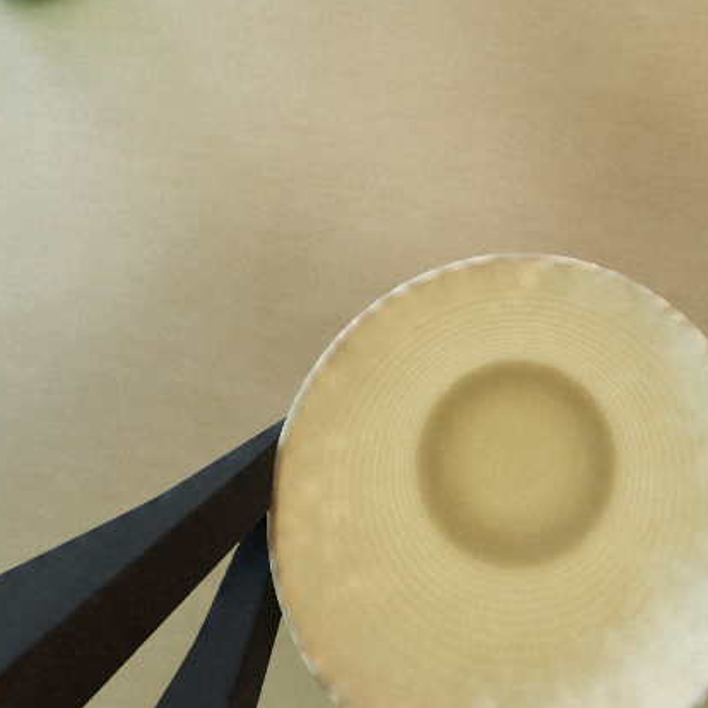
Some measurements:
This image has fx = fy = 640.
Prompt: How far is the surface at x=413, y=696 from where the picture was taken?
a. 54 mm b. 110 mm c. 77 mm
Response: b

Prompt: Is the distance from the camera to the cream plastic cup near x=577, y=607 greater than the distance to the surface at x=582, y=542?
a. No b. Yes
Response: a

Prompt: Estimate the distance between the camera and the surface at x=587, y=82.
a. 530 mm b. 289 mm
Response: b

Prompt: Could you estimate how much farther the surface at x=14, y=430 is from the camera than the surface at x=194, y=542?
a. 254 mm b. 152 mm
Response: a

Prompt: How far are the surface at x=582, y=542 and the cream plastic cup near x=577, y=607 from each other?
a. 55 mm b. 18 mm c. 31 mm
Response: c

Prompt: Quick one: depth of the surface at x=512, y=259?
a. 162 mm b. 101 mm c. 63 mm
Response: b

